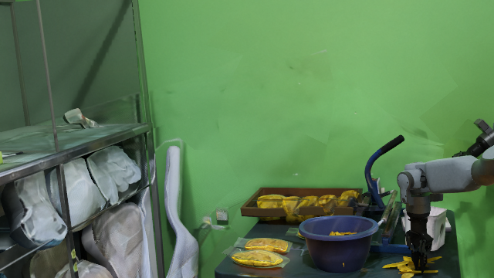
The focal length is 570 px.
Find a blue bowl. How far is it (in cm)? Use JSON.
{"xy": [350, 245], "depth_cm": 185.0}
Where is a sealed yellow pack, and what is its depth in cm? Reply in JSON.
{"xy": [329, 208], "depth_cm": 230.5}
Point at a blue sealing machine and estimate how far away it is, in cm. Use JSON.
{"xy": [369, 201], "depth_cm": 243.3}
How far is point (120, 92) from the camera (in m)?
2.929
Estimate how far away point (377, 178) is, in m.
2.524
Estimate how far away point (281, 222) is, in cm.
245.8
